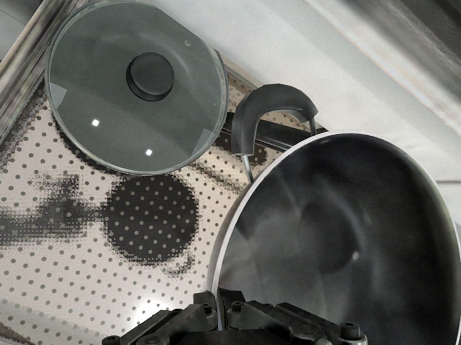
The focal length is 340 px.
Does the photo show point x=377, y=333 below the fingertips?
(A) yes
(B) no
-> A
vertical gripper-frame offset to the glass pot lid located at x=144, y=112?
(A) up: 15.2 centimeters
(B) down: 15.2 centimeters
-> A
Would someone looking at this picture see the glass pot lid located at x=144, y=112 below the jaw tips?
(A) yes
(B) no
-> B
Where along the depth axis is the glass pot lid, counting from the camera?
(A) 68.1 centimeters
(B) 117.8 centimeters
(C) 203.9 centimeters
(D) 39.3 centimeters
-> D
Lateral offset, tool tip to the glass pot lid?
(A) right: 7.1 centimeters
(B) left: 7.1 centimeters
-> B
